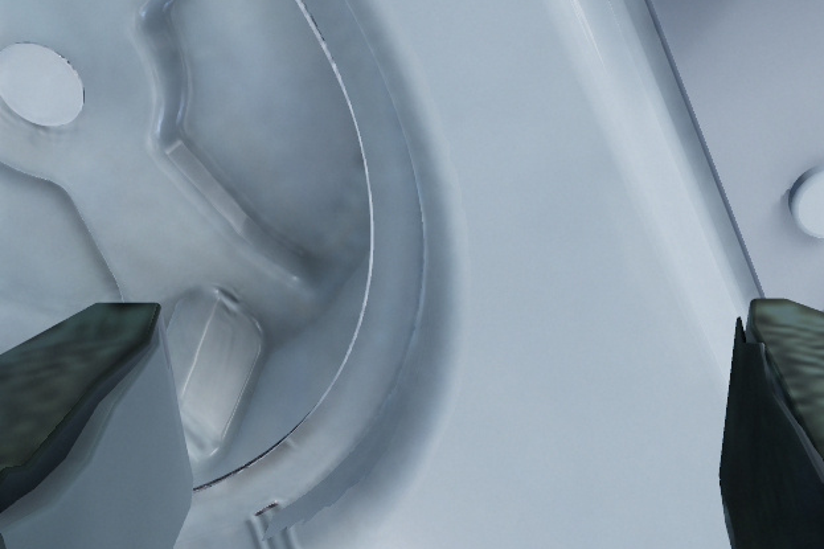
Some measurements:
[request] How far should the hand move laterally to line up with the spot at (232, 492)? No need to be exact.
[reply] 0.07 meters to the left
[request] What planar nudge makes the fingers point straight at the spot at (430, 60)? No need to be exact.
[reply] 0.01 meters to the left / 0.02 meters up
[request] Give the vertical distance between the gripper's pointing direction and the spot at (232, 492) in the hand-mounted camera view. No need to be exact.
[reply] 0.11 meters down
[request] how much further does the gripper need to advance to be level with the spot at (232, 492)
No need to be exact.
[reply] ~0.13 meters
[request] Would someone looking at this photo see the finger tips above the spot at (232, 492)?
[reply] yes
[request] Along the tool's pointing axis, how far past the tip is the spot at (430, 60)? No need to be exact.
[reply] ~0.08 meters
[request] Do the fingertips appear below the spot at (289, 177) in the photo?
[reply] yes
